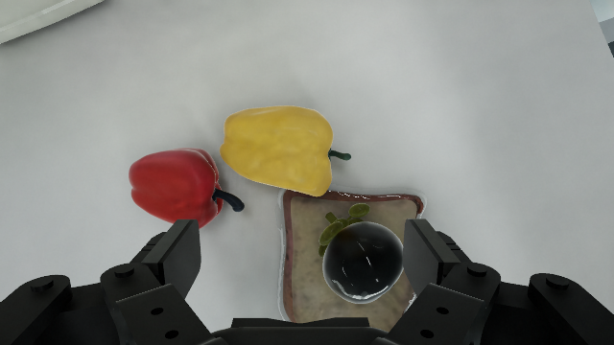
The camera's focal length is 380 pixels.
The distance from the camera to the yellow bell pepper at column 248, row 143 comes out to 28 cm.
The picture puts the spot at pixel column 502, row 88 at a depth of 31 cm.
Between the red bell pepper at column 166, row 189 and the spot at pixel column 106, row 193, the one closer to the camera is the red bell pepper at column 166, row 189.
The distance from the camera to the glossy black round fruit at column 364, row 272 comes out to 26 cm.
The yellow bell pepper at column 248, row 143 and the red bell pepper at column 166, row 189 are 7 cm apart.
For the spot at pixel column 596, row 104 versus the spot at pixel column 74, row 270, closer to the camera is the spot at pixel column 596, row 104.
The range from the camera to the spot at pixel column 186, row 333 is 7 cm.
